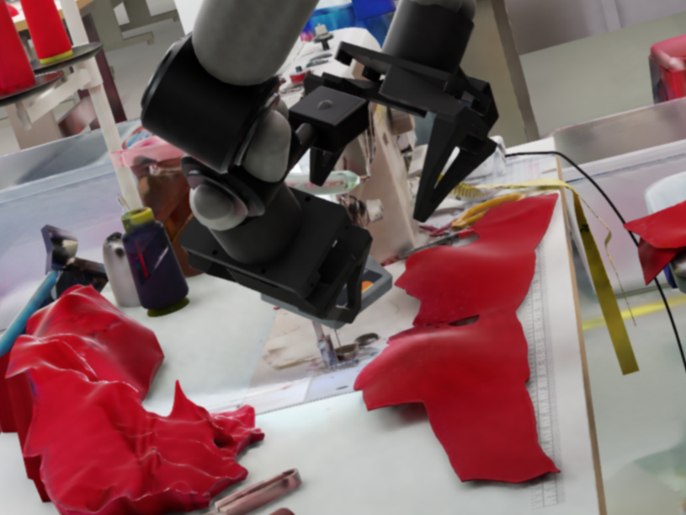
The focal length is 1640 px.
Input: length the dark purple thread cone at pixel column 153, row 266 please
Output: Taking its longest dimension, the dark purple thread cone at pixel column 153, row 266 measures about 0.12 metres.
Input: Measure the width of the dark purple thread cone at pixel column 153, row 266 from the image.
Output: The dark purple thread cone at pixel column 153, row 266 measures 0.05 metres across.
